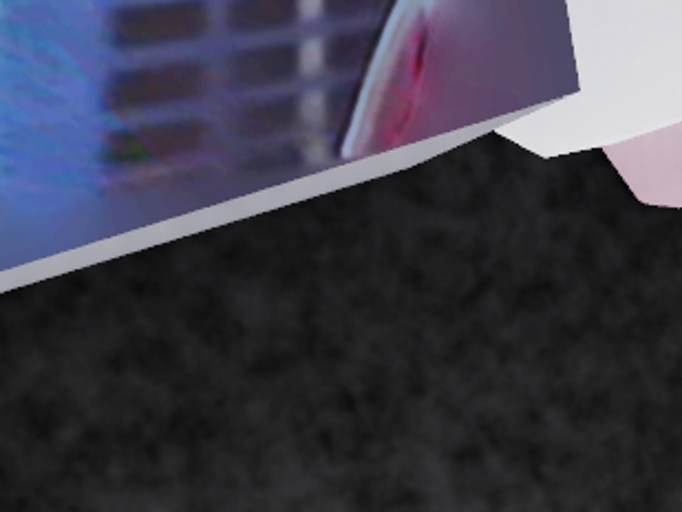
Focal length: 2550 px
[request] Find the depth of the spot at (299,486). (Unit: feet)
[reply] 5.4 feet
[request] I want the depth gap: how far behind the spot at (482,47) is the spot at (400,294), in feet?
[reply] 1.1 feet
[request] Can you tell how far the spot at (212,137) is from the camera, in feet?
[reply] 4.2 feet
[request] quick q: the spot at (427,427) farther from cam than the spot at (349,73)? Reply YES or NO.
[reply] YES
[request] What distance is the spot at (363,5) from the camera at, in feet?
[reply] 4.4 feet
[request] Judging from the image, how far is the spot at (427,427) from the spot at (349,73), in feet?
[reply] 1.4 feet
